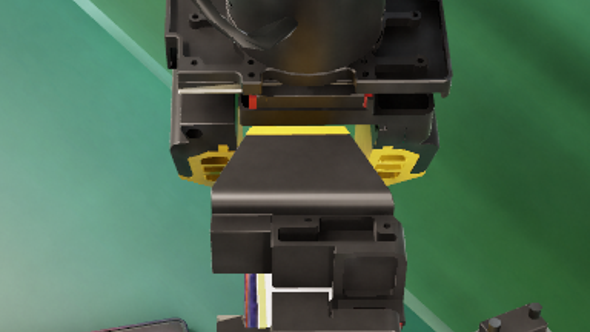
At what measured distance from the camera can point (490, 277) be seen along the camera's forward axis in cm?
62.7

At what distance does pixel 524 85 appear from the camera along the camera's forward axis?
66.6 cm

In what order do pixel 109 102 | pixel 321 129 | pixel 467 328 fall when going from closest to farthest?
pixel 321 129 → pixel 467 328 → pixel 109 102

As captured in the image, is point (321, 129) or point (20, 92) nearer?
point (321, 129)

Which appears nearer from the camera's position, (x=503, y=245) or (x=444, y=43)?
(x=444, y=43)

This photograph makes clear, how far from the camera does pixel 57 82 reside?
0.665 metres

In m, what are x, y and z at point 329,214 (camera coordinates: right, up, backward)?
(0.011, -0.016, -0.421)

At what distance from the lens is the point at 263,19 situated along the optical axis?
43.2 centimetres

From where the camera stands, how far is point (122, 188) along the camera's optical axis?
25.32 inches

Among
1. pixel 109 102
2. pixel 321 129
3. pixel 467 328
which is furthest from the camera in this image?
pixel 109 102

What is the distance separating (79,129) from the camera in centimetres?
65.5

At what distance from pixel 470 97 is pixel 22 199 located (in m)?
0.236

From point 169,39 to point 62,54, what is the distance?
0.743 feet

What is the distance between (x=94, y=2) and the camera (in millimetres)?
684

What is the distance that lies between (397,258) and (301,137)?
2.30 inches

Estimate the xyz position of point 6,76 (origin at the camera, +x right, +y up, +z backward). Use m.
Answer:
(-0.150, 0.047, -0.666)

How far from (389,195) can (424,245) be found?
0.718 feet

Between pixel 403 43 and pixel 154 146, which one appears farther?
pixel 154 146

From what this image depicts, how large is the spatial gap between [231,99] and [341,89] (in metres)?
0.046

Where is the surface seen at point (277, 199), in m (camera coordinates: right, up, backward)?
(-0.006, -0.011, -0.418)

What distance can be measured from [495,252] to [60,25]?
10.12 inches

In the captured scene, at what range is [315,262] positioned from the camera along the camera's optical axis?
411mm

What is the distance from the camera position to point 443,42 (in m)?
0.461
